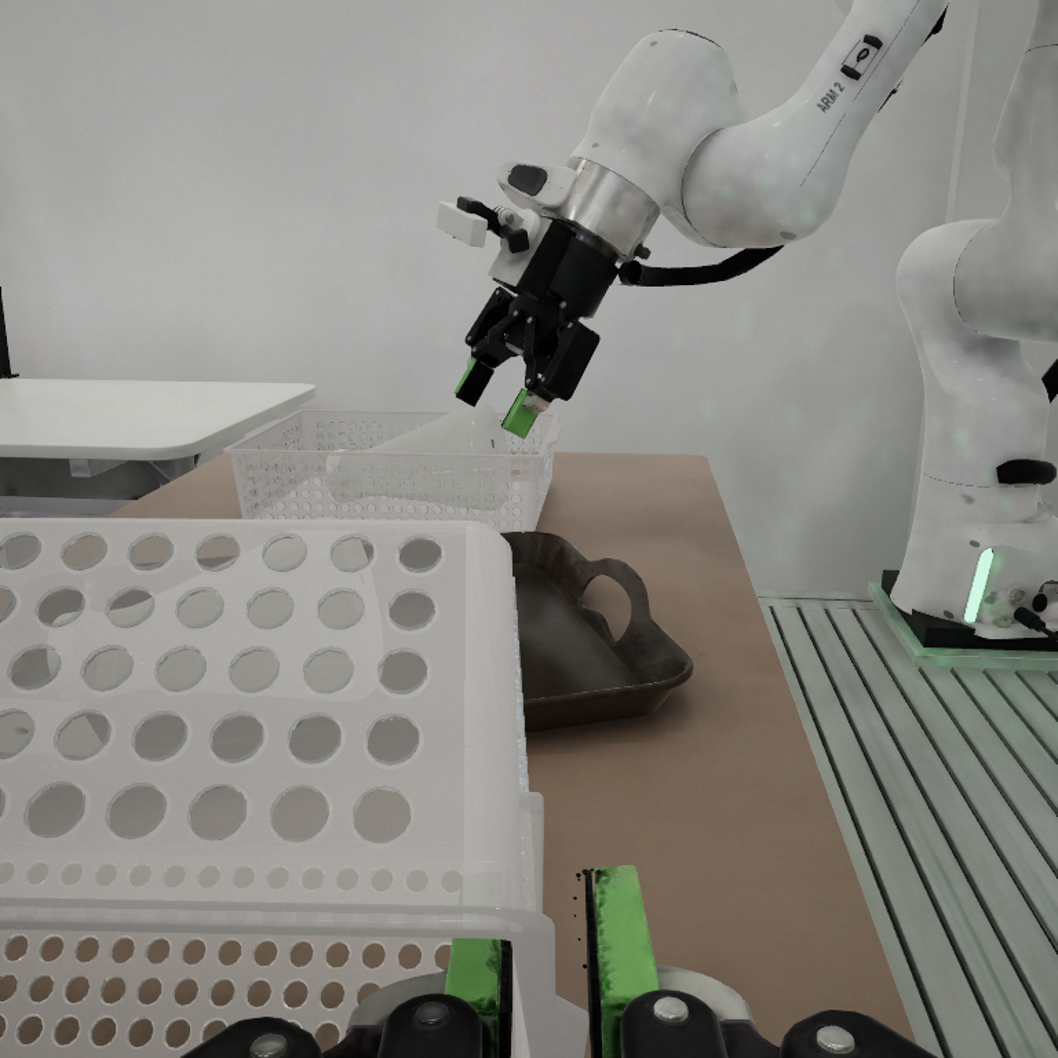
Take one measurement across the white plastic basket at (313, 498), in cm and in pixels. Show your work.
Real span ≈ 28.8 cm
Edges: (231, 466), (552, 473)
Span in pixels = √((552 - 231)² + (473 - 466)²) = 321 px
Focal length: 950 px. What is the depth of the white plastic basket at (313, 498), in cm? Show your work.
Depth = focal length × real span / span in pixels = 950 × 28.8 / 321 = 85.2 cm
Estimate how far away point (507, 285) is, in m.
0.79
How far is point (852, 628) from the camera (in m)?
1.01
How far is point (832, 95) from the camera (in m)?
0.70
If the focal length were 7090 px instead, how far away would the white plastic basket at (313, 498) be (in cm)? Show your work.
Depth = focal length × real span / span in pixels = 7090 × 28.8 / 321 = 636.1 cm
